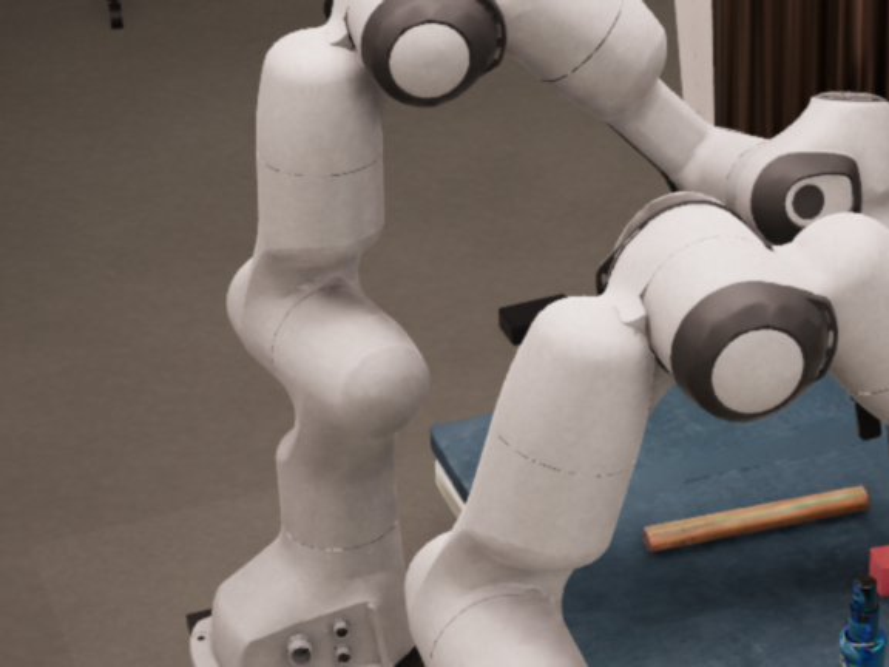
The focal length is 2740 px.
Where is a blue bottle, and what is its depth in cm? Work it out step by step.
Pixel: (865, 649)
Opposite edges: (839, 633), (887, 635)
Size in the image = √((887 - 839)² + (635 - 633)²) = 48 px
Physical size ≈ 4.1 cm
Distance from the camera = focal length × physical size / size in the image = 2740 × 4.1 / 48 = 234.0 cm
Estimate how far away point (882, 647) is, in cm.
234.0
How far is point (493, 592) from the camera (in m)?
2.068
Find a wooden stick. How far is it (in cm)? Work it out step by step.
Pixel: (794, 511)
Opposite edges: (643, 540), (868, 497)
Size in the image = √((868 - 643)² + (540 - 497)²) = 229 px
Physical size ≈ 24.2 cm
Distance from the camera = focal length × physical size / size in the image = 2740 × 24.2 / 229 = 289.6 cm
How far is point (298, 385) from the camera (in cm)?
243.5
